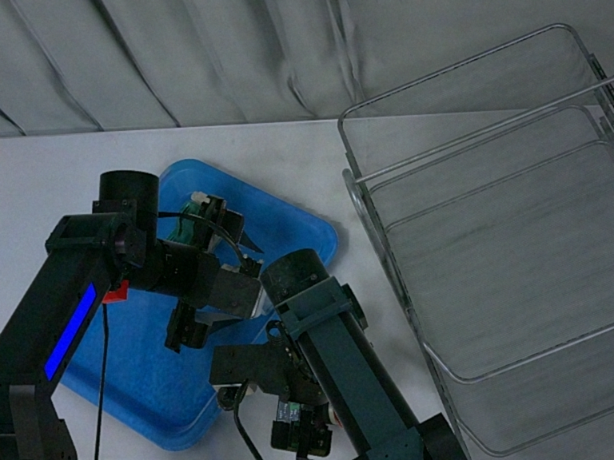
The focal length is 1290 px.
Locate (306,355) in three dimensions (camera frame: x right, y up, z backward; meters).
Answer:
(0.000, -0.105, -1.078)

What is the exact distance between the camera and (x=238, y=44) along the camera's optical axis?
1502mm

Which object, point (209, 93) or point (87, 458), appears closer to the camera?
point (87, 458)

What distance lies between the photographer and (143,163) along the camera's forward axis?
1.636 metres

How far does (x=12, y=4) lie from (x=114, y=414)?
0.488m

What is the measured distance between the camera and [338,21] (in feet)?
4.749

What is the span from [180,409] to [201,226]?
0.684 ft

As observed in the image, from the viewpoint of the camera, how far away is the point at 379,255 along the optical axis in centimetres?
124.5

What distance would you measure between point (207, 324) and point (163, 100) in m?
0.358

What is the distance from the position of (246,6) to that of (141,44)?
0.506ft

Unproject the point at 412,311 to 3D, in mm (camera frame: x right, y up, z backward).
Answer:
(99, -76, -1211)

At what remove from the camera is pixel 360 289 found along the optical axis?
1453 mm

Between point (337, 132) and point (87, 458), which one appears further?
point (337, 132)

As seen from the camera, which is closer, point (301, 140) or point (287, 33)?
point (287, 33)

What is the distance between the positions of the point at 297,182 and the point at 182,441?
0.353 meters

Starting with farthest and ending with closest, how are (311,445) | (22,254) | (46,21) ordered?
(22,254)
(46,21)
(311,445)

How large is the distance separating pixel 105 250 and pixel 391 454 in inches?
15.96

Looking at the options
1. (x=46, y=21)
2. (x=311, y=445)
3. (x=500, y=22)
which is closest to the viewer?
(x=311, y=445)

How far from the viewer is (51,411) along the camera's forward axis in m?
1.063

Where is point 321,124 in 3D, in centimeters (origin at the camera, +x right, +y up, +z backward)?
(1.8, 13.0, -159.2)

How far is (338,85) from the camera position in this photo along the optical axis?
1544 mm

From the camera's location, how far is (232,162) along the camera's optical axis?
5.244ft

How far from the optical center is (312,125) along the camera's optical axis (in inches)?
62.79
